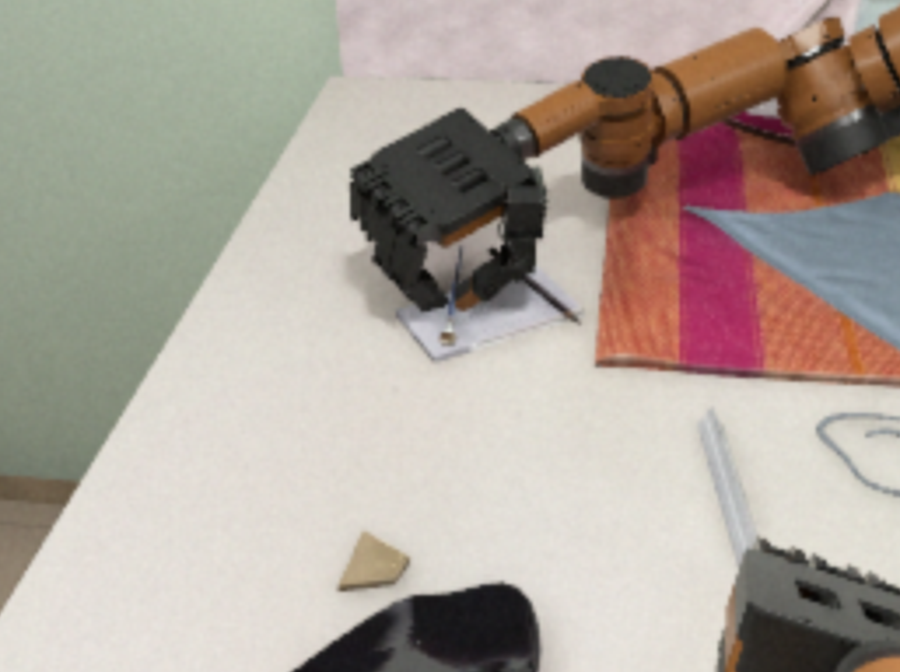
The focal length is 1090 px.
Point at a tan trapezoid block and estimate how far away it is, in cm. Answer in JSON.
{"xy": [379, 568], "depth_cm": 87.2}
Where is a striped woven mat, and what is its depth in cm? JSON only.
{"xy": [761, 320], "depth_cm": 113.6}
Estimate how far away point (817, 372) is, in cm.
106.0
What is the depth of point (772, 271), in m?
1.211
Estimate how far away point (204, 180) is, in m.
1.857
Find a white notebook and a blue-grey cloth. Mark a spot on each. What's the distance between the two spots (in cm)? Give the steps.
White notebook: pixel (534, 316), depth ≈ 114.9 cm
Blue-grey cloth: pixel (863, 246), depth ≈ 124.1 cm
Difference in the image plane ≈ 38.9 cm
Depth difference = 124.1 - 114.9 = 9.2 cm
Distance = sqrt(difference in the image plane^2 + depth difference^2) = sqrt(38.9^2 + 9.2^2) = 40.0 cm
